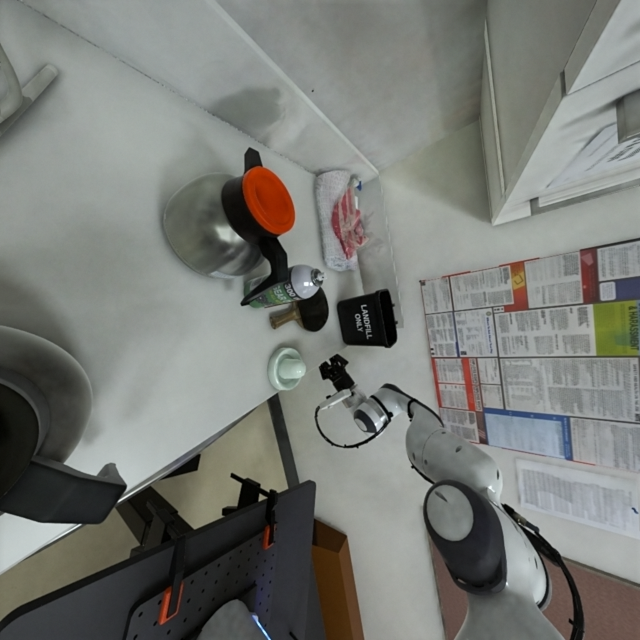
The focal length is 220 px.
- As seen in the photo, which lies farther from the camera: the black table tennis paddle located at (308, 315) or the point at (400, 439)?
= point at (400, 439)
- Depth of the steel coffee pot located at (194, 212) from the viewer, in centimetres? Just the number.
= 30.5
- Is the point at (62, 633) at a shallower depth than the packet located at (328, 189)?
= Yes.
